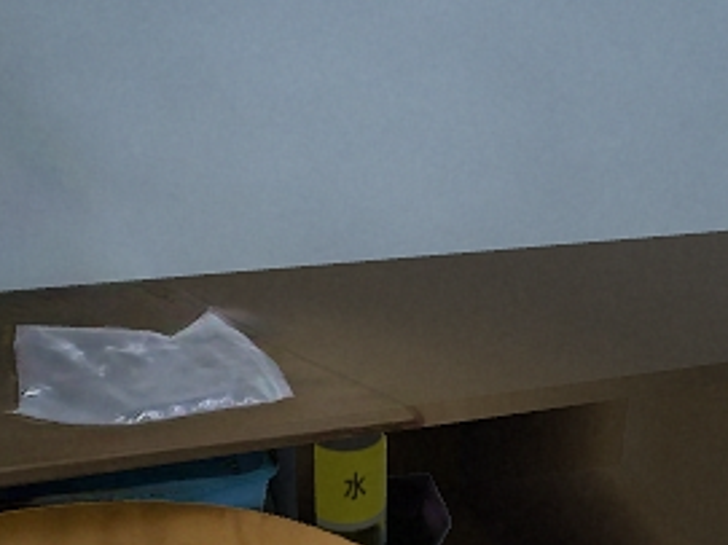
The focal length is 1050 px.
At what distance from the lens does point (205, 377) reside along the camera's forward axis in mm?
873

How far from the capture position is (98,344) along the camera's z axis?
3.065 ft

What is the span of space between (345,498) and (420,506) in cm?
16.6

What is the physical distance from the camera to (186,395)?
0.85 metres

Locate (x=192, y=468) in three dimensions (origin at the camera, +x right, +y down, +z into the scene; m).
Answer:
(-0.170, 0.193, 1.023)

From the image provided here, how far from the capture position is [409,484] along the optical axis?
43.59 inches

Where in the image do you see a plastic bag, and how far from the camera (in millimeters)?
(205, 363), 903 millimeters

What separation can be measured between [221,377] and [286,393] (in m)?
0.06

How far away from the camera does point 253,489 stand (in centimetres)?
89.0

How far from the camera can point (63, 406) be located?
0.83 meters

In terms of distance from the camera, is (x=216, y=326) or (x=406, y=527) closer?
(x=216, y=326)

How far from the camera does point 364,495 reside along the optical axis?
953 millimetres

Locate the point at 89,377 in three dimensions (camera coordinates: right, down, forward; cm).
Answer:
(-23.1, 8.8, 87.7)

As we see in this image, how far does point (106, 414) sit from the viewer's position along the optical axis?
827 millimetres

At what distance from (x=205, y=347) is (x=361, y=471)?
0.18 meters

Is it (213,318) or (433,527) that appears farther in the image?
(433,527)

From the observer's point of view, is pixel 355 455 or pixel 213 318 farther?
pixel 213 318

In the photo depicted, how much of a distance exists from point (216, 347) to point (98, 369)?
0.10 meters
